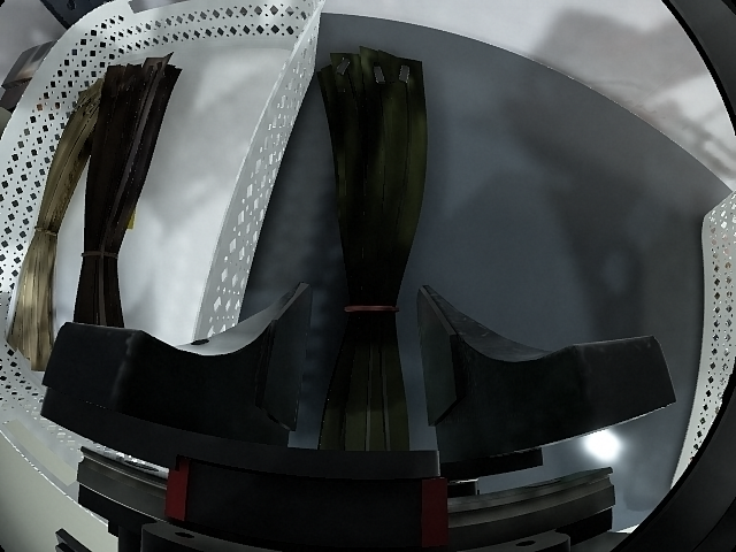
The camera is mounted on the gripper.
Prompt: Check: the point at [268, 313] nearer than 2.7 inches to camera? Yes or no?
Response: no

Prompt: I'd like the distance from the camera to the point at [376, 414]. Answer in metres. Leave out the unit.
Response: 0.140

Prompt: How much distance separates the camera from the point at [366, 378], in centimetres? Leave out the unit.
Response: 14.3

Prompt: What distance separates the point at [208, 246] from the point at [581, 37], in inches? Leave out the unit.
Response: 12.1

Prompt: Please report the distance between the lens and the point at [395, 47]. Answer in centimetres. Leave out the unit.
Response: 18.5

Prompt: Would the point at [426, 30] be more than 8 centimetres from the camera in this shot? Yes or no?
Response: yes

